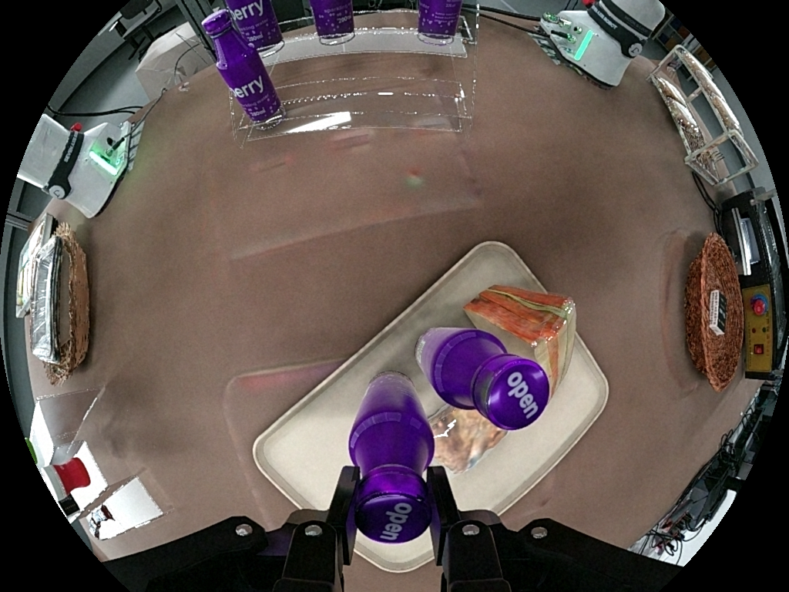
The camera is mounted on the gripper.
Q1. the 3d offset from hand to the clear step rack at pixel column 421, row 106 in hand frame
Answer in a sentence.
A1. Using the gripper's own axes, the move from the fingertips to the clear step rack at pixel column 421, row 106 is 0.036 m right, 0.352 m up and 0.178 m forward.

